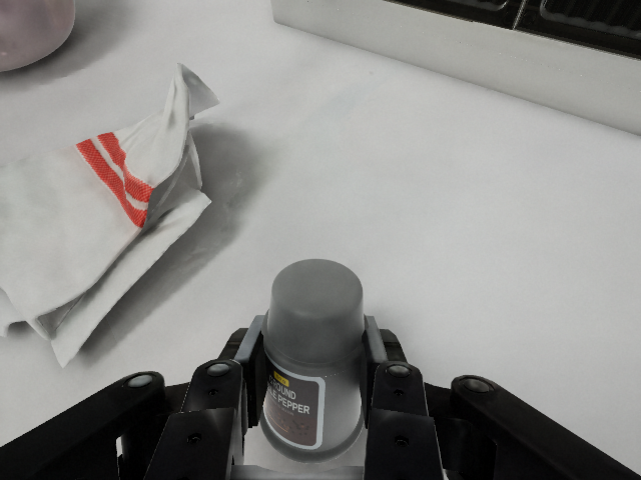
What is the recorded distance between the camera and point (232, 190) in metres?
0.242

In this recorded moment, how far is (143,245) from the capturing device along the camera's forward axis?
0.186m

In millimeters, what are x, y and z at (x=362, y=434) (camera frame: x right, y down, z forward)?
(19, 90, 158)

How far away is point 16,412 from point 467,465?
0.216m

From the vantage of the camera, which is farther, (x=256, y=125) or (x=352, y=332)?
(x=256, y=125)

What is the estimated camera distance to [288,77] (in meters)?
0.305

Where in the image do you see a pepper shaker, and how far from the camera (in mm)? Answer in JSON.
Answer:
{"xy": [311, 375], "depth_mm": 104}

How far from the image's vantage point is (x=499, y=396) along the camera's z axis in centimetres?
7.8

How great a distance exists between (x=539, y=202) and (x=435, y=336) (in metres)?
0.114

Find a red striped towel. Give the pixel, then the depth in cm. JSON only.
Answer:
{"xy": [96, 236], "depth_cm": 19.5}

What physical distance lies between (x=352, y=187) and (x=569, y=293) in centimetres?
13.9

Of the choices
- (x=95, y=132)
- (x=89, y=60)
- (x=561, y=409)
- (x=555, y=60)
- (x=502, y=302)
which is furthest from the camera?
(x=89, y=60)

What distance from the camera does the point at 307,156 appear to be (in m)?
0.253

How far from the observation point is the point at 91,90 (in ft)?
1.050

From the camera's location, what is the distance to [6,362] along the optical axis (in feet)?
0.623

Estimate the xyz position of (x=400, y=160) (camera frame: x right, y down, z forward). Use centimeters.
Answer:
(5.7, -5.7, 24.4)

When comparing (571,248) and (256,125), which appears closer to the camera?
(571,248)

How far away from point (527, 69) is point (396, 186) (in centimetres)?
13.3

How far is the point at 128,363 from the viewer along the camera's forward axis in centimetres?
18.4
